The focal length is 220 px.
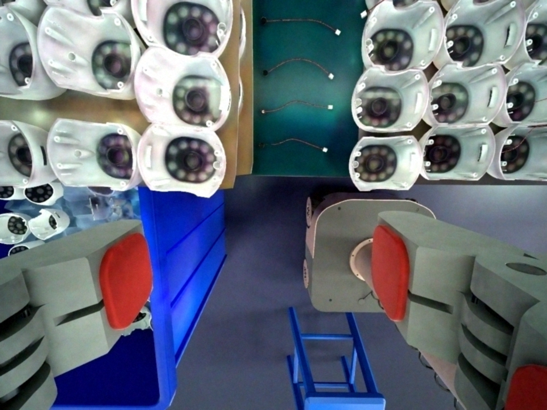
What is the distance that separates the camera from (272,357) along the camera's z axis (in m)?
1.275

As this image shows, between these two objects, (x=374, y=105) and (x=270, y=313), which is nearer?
(x=374, y=105)

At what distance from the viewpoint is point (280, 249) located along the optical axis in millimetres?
1142

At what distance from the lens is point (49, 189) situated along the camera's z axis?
0.552 meters

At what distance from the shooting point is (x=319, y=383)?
110.5cm

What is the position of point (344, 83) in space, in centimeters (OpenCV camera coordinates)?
(8.8, -15.1, 26.9)

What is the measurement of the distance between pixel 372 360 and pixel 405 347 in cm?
20.6

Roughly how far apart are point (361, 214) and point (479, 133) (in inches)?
24.87

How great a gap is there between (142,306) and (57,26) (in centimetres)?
25.6

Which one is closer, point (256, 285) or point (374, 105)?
point (374, 105)

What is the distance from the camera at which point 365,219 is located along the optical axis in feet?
2.820

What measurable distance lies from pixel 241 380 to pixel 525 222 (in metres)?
1.785

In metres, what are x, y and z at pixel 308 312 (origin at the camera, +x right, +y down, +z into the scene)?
(0.196, 0.599, 1.216)

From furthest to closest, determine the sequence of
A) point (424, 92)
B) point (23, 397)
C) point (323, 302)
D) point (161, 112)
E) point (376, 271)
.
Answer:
point (323, 302)
point (424, 92)
point (161, 112)
point (376, 271)
point (23, 397)

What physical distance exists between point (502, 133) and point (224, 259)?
1.042 meters

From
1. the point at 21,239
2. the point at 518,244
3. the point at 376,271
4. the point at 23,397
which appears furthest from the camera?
the point at 518,244

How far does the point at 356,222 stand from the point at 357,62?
0.683 meters

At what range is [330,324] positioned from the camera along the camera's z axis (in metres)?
1.233

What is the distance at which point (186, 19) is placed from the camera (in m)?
0.202

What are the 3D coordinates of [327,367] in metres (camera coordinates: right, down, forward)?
(0.319, 0.962, 1.290)

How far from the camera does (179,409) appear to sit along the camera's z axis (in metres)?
1.350

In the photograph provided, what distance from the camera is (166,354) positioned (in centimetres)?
46.1

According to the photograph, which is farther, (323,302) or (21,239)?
(323,302)
